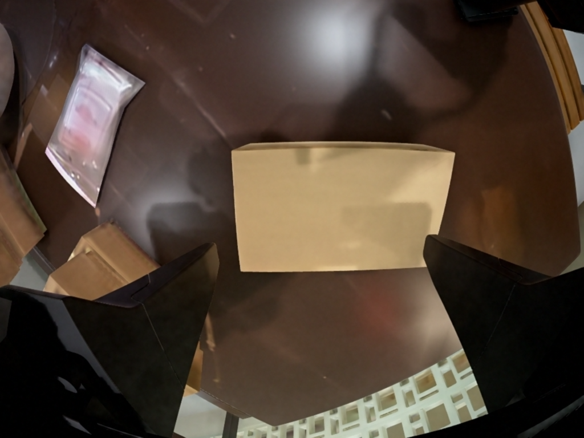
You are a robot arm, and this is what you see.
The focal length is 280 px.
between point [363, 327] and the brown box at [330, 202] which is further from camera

Point [363, 327].

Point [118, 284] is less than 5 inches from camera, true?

Nope.

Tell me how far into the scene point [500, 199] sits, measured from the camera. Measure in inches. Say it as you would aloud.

Eight inches.

